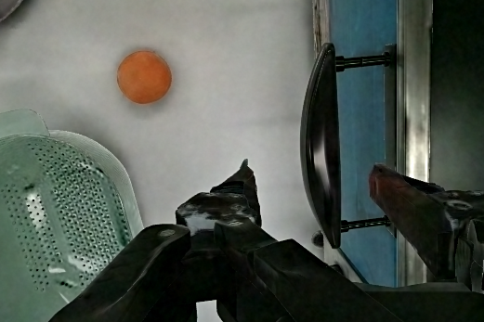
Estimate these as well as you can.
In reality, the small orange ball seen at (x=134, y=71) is 6 centimetres wide.
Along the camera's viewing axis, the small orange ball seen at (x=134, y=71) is 41 centimetres out.
